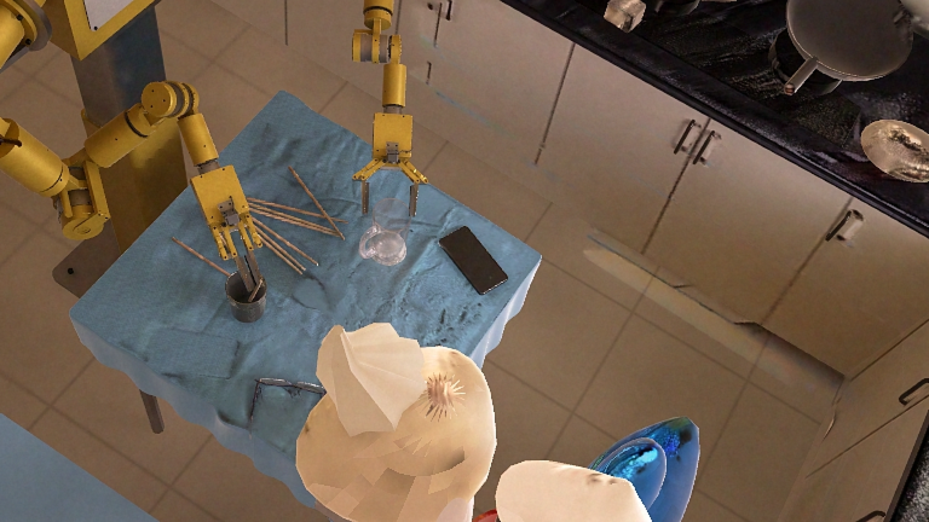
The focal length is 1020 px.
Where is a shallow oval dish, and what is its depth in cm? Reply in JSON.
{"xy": [907, 146], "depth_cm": 248.0}
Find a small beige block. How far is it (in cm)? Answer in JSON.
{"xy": [623, 19], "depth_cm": 259.5}
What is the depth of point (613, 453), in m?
2.16
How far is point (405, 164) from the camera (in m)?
2.22
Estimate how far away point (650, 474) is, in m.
2.11
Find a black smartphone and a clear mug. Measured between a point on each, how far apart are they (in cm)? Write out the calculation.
Black smartphone: at (465, 244), depth ≈ 229.8 cm
Clear mug: at (392, 248), depth ≈ 219.6 cm
Difference across the image ≈ 15.6 cm
Depth difference = 229.8 - 219.6 = 10.2 cm
Distance = √(difference across the image² + depth difference²) = √(15.6² + 10.2²) = 18.6 cm
